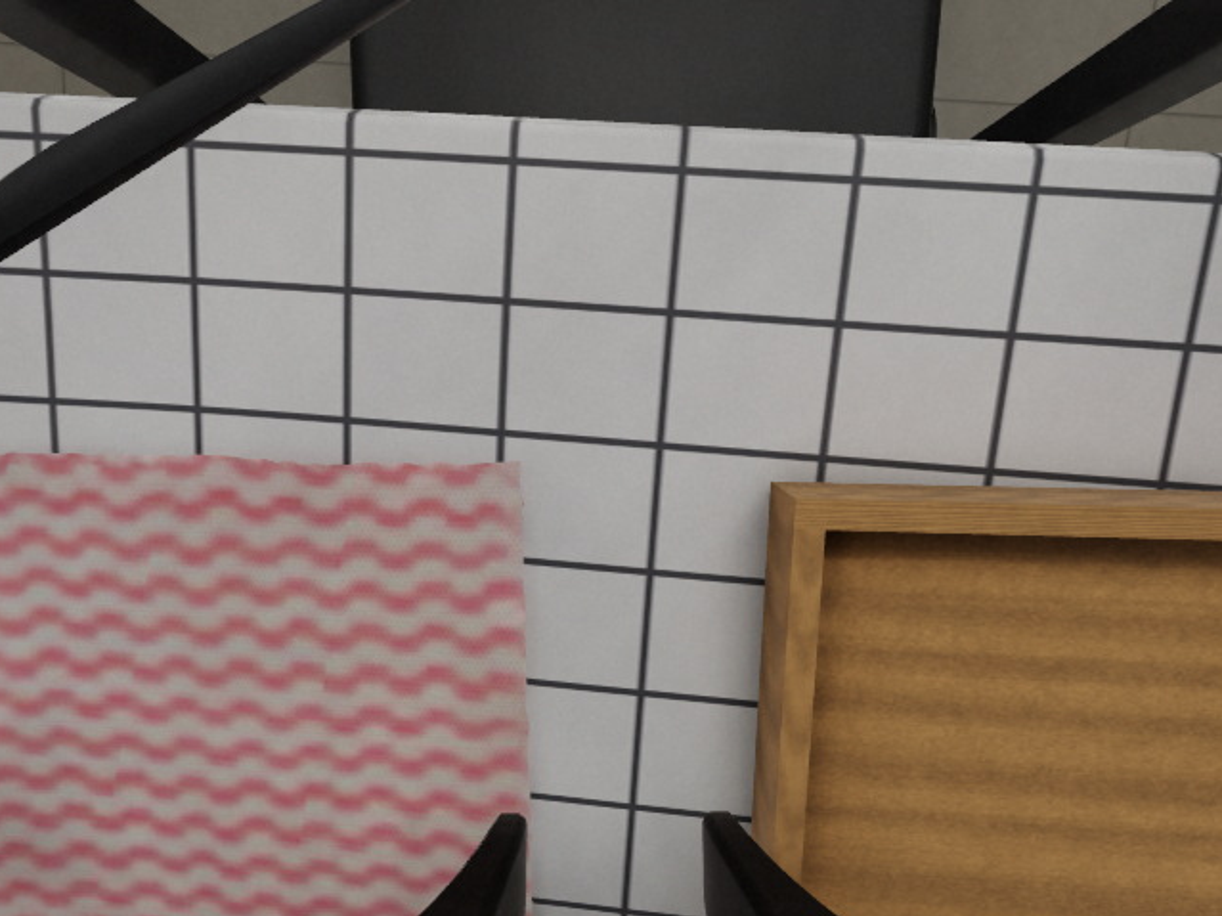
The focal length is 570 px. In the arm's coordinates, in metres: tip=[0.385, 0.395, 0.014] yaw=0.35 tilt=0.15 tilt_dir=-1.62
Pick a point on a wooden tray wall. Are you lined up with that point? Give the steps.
Wooden tray wall: at (1156, 517)
Spot straight below the gripper: (617, 710)
Error right in the picture ≈ 0.132 m
Error up in the picture ≈ 0.071 m
Picture right, in the arm's axes = (cos(yaw), sin(yaw)) = (cos(0.35), sin(0.35)) = (0.939, 0.343)
Picture up, in the arm's axes = (-sin(yaw), cos(yaw)) = (-0.343, 0.939)
Move = error right · picture right + error up · picture up = 0.132 · (0.939, 0.343) + 0.071 · (-0.343, 0.939) = (0.100, 0.112) m
Goal = tip + move = (0.385, 0.395) + (0.100, 0.112) = (0.485, 0.507) m
Distance to move = √(0.100² + 0.112²) = 0.150 m
Lined up (within 0.02 m)? 0.150 ≥ 0.02, so no
